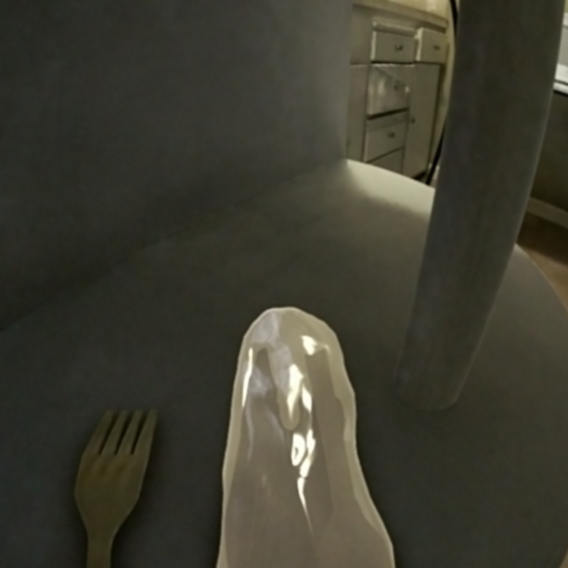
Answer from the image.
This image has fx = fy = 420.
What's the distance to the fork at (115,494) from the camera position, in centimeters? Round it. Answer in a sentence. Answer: Relative to the camera, the fork at (115,494) sits at a depth of 12cm.
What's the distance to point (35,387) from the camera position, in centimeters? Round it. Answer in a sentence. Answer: Relative to the camera, point (35,387) sits at a depth of 17cm.
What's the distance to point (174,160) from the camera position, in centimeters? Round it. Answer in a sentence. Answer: Relative to the camera, point (174,160) sits at a depth of 28cm.
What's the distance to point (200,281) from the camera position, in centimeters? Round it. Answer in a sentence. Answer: Relative to the camera, point (200,281) sits at a depth of 25cm.
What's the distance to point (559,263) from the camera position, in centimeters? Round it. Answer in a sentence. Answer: Relative to the camera, point (559,263) sits at a depth of 157cm.
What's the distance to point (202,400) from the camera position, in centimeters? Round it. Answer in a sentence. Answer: Relative to the camera, point (202,400) sits at a depth of 17cm.
